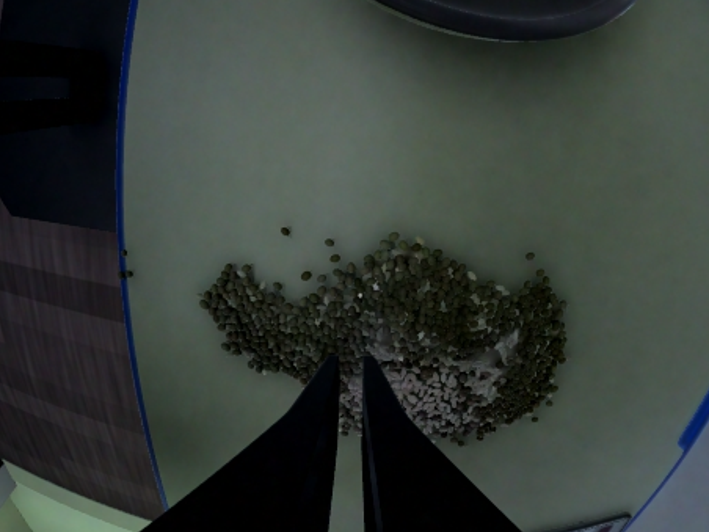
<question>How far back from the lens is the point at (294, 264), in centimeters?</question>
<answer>19.1 centimeters</answer>
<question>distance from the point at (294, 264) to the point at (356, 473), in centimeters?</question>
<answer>15.1 centimeters</answer>
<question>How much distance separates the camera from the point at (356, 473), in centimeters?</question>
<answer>24.4 centimeters</answer>
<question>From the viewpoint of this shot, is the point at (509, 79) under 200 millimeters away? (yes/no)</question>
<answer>yes</answer>
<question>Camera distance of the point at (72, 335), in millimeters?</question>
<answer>1146 millimeters</answer>
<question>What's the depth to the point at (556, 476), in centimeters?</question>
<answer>25.0 centimeters</answer>
